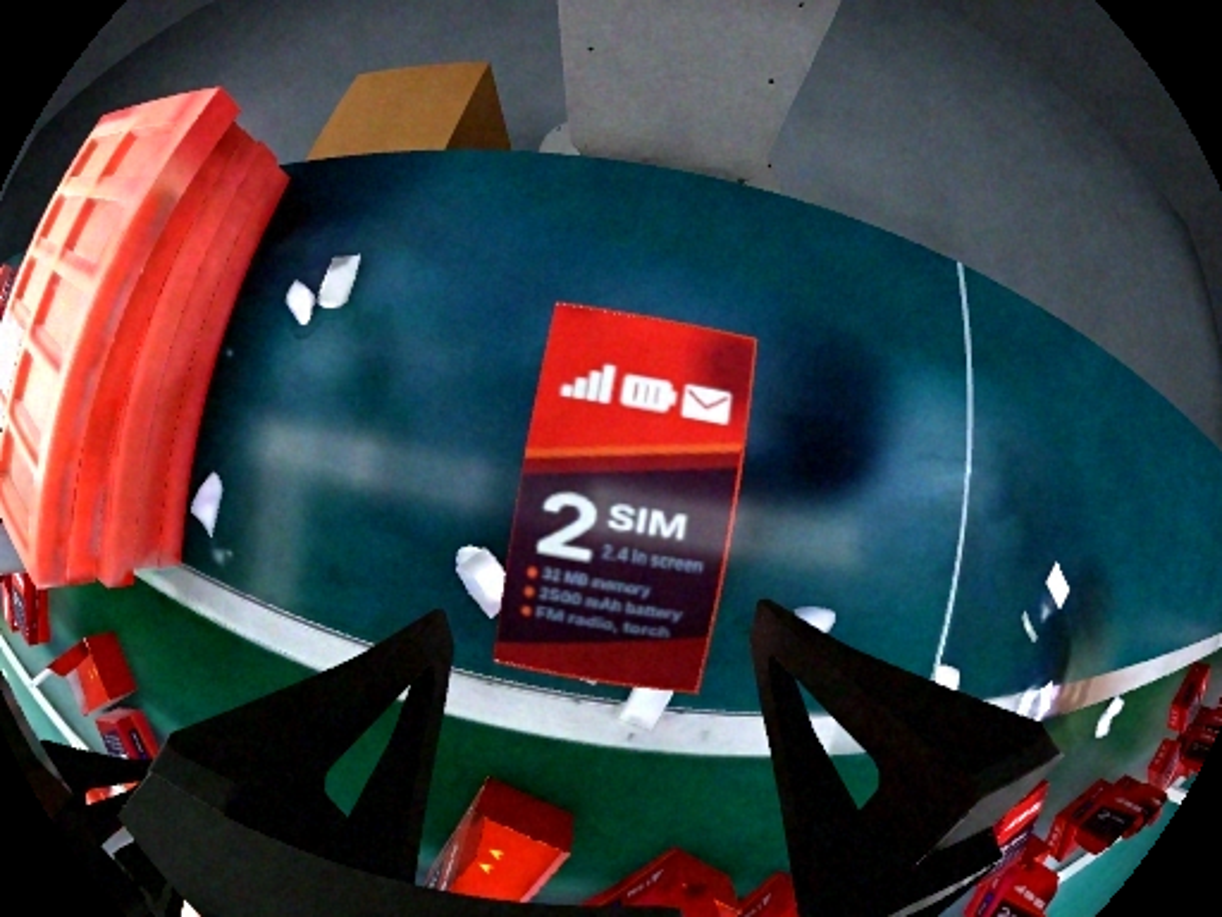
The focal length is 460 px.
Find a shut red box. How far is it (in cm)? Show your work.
Position in the image: (626, 428)
Endpoints: (520, 482), (735, 517)
Span in pixels = sqrt((735 - 520)^2 + (517 - 482)^2) = 218 px
Physical span: about 8.0 cm
Depth = focal length * physical span / span in pixels = 460 * 8.0 / 218 = 16.9 cm
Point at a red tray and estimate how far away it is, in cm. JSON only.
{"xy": [161, 462], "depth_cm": 27.1}
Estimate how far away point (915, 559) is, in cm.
32.3
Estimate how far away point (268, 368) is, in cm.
32.6
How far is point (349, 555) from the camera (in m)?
0.315
